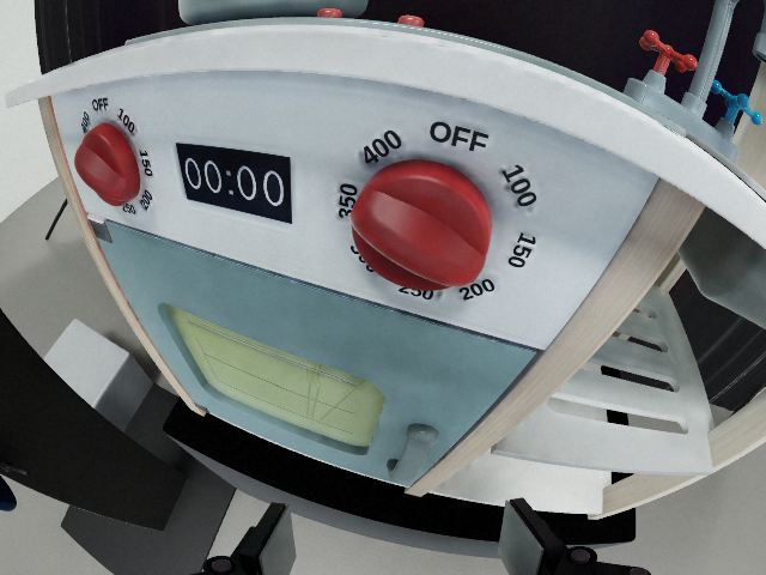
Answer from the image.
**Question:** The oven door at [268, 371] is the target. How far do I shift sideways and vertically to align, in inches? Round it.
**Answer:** 3 inches to the left, then 2 inches up

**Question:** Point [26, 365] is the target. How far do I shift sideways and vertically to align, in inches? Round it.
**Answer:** 16 inches to the left, then 1 inch up

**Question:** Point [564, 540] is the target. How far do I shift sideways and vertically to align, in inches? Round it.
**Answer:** 8 inches to the right, then 7 inches down

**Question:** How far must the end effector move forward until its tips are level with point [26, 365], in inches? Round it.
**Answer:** 3 inches

